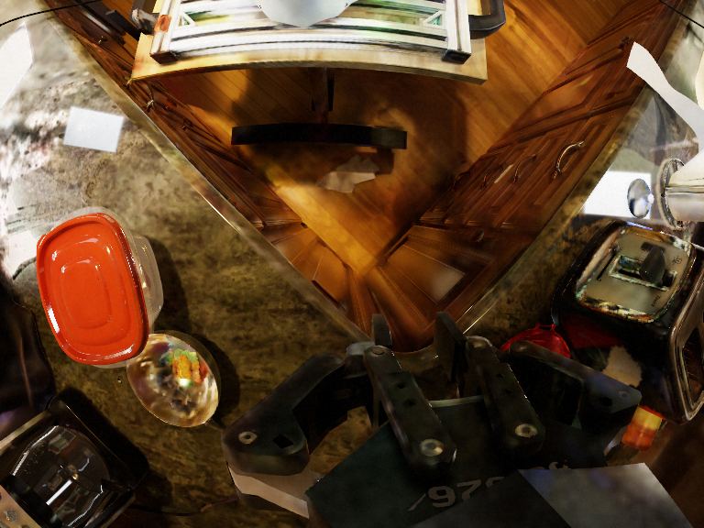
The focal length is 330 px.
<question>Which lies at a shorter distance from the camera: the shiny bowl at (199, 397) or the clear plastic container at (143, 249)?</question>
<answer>clear plastic container</answer>
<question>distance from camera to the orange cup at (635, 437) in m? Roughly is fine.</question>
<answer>0.37</answer>
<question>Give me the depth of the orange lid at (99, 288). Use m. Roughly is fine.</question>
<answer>0.26</answer>
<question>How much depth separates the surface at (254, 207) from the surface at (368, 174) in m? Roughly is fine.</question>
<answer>0.68</answer>
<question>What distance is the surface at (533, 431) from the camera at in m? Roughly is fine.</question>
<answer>0.06</answer>
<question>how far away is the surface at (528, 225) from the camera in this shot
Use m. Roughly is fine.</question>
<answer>0.46</answer>
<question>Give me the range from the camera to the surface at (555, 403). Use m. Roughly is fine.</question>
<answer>0.10</answer>
